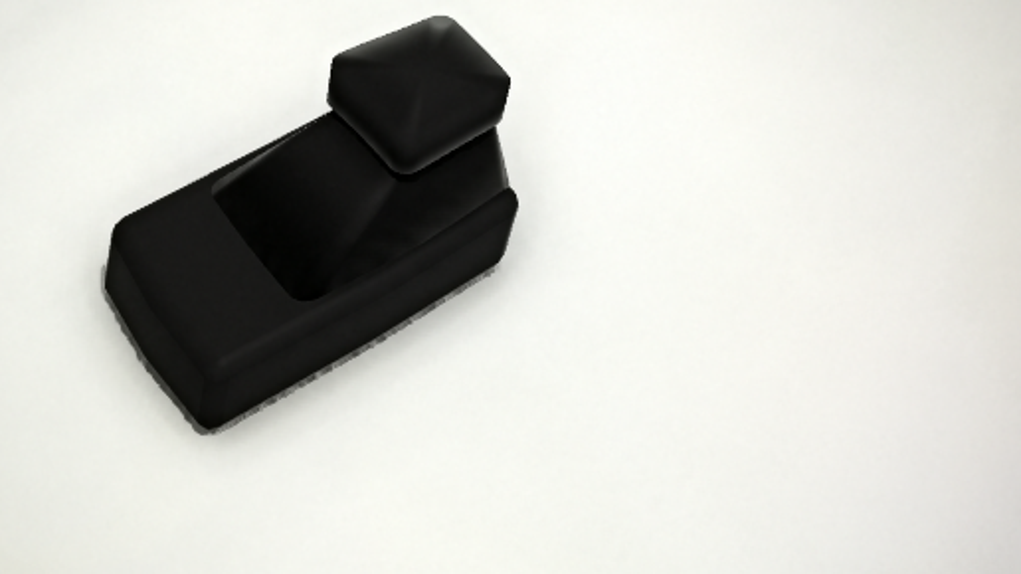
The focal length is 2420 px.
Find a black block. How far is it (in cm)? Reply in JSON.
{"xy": [378, 167], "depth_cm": 67.0}
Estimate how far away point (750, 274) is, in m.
0.703
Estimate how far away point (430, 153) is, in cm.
66.5
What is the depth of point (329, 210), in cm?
66.7
